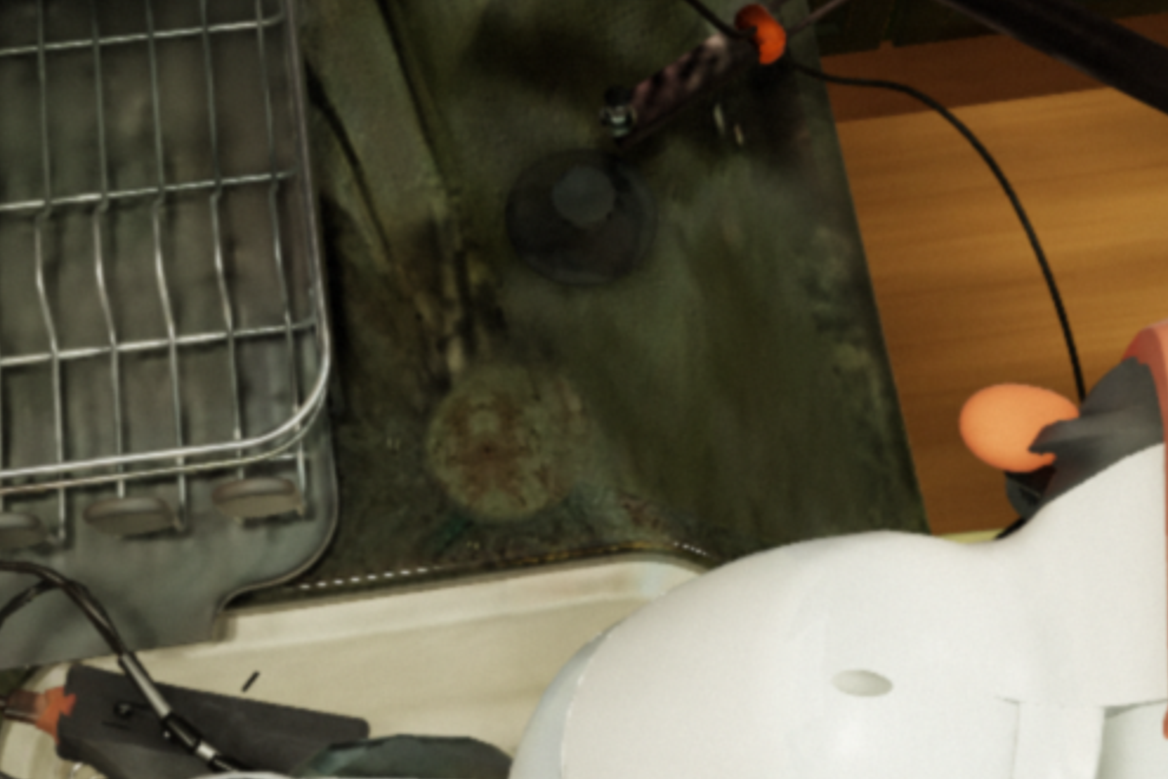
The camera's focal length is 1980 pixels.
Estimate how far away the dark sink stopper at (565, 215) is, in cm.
110.7
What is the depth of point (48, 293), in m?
1.057
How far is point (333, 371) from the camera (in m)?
0.994
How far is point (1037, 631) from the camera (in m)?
0.446
